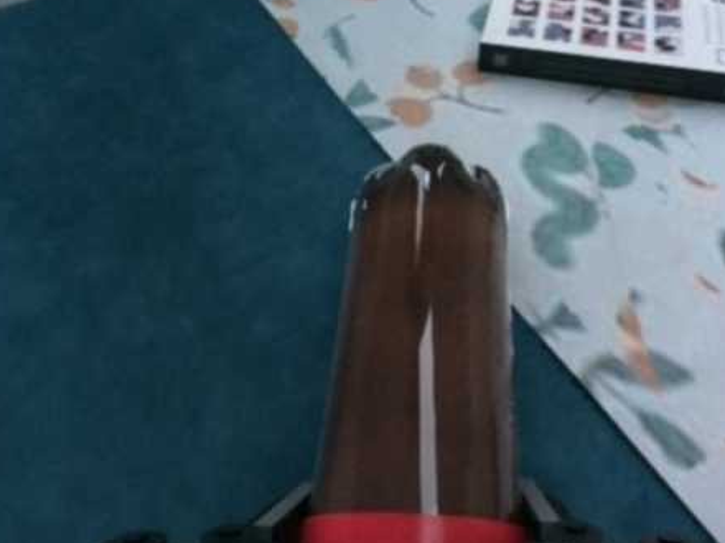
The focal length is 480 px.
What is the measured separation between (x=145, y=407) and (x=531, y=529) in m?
0.145

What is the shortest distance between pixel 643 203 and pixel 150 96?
0.865 ft

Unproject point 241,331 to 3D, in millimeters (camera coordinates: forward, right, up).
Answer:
(202, -46, -25)

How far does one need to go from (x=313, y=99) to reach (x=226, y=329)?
0.142 meters

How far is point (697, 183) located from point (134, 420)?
10.24 inches

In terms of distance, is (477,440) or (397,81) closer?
(477,440)

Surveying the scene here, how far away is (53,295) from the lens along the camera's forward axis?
0.734 ft

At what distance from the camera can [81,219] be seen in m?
0.247

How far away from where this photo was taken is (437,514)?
0.101 m

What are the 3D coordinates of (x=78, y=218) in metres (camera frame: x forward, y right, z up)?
(0.248, -0.127, 0.023)

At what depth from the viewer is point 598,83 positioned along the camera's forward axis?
0.253 meters

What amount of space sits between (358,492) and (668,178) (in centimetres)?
20.5

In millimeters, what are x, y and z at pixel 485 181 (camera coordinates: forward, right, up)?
(166, 44, 30)

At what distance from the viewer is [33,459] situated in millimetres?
183

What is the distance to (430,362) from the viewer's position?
12.2 cm

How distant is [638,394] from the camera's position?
0.525 ft

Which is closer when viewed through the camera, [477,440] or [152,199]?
[477,440]

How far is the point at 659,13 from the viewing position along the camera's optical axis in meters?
0.258

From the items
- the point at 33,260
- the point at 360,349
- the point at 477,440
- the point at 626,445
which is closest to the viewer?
the point at 477,440

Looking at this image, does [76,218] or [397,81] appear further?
[397,81]

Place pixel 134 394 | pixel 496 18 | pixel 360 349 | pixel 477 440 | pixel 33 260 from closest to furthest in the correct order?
pixel 477 440 < pixel 360 349 < pixel 134 394 < pixel 33 260 < pixel 496 18

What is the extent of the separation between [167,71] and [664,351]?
11.73 inches

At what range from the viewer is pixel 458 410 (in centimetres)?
11.5
